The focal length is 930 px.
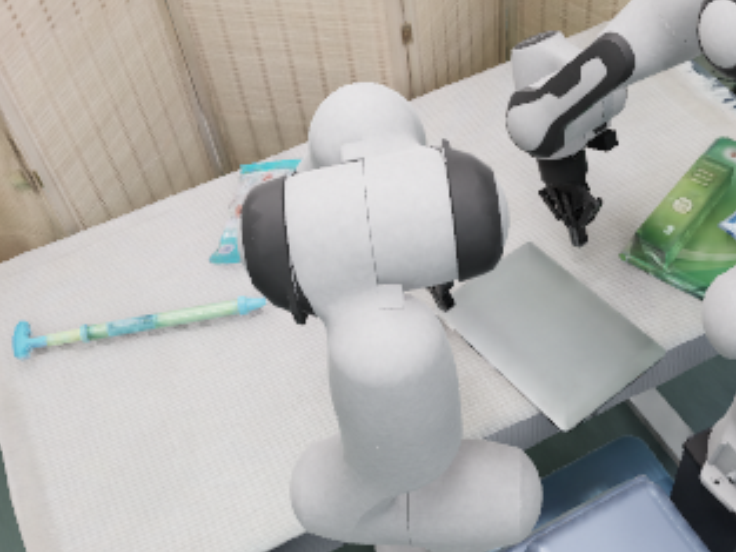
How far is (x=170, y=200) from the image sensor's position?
1755mm

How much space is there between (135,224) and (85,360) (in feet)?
0.990

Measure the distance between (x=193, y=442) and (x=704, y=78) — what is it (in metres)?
1.176

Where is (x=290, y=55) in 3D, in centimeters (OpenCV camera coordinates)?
(-16.0, -45.6, 193.0)

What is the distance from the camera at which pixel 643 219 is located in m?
1.589

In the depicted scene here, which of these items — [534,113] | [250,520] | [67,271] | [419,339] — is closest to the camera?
[419,339]

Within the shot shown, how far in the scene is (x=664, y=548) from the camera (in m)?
1.194

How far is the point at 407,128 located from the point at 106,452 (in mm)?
863

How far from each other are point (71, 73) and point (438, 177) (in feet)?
3.831

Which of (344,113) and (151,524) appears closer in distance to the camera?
(344,113)

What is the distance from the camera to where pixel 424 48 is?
6.260 feet

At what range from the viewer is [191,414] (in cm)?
144.8

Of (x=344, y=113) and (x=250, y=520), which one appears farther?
(x=250, y=520)

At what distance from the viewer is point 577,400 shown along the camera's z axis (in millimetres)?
1365

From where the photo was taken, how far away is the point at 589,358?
140.8cm

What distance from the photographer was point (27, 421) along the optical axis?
4.844ft

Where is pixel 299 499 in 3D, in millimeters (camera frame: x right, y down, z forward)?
(-68, 222, 926)
